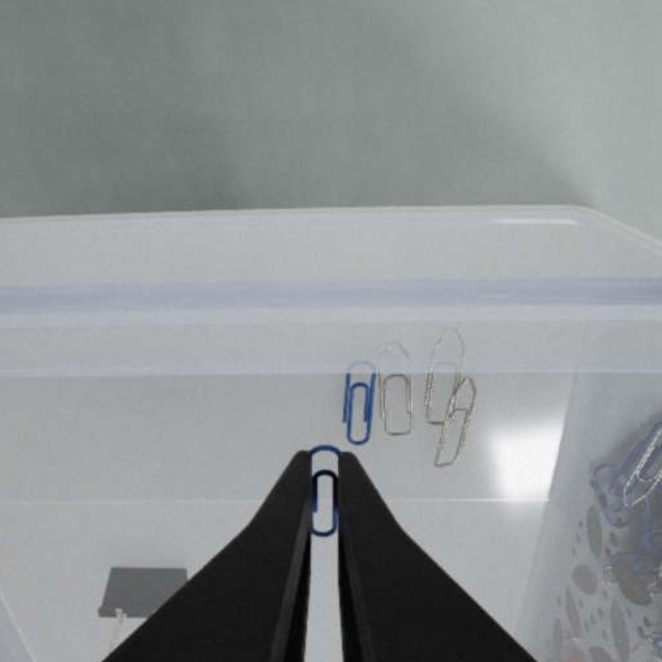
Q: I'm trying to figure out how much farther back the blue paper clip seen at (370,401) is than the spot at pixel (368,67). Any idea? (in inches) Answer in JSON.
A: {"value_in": 1.3}
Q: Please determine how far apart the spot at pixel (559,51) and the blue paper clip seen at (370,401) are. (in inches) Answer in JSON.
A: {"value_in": 3.5}
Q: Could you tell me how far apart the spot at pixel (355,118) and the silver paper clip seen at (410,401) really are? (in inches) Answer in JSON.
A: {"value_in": 2.8}
